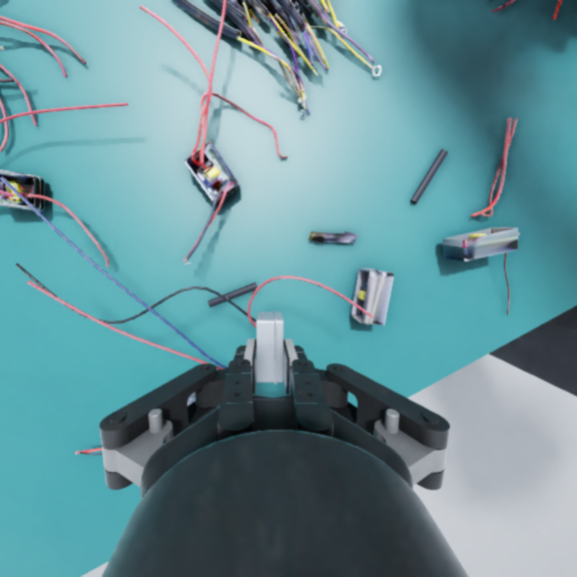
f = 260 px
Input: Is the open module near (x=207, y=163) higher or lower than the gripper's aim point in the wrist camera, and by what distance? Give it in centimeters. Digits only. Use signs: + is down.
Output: -14.1
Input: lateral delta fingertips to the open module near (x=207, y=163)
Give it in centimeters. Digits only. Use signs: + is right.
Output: -4.9
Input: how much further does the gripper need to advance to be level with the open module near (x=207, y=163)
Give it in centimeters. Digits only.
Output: 5.1
